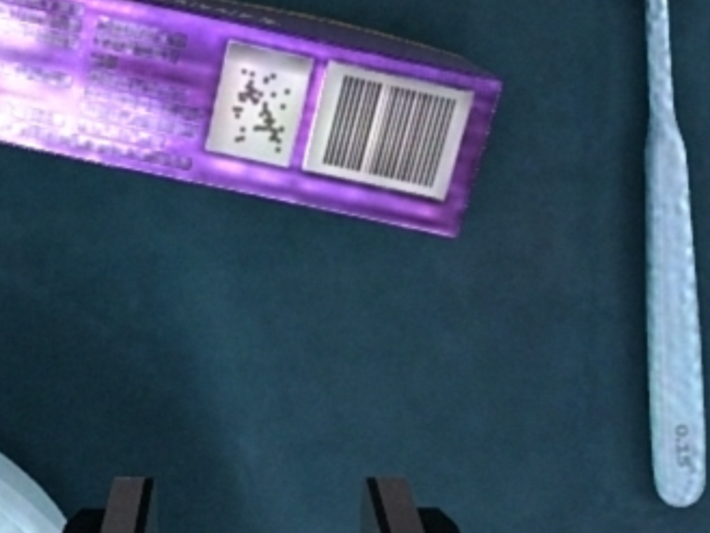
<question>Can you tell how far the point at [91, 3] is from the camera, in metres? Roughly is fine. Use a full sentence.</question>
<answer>The range from the camera to the point at [91, 3] is 0.21 metres.</answer>
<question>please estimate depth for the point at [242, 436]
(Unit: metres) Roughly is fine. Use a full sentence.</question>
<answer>Seen from the camera, the point at [242, 436] lies at a depth of 0.31 metres.</answer>
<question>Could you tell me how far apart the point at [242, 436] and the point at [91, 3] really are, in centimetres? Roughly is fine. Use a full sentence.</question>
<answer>A straight line from the point at [242, 436] to the point at [91, 3] would be 14 centimetres long.</answer>
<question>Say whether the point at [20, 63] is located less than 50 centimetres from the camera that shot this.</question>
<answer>Yes</answer>
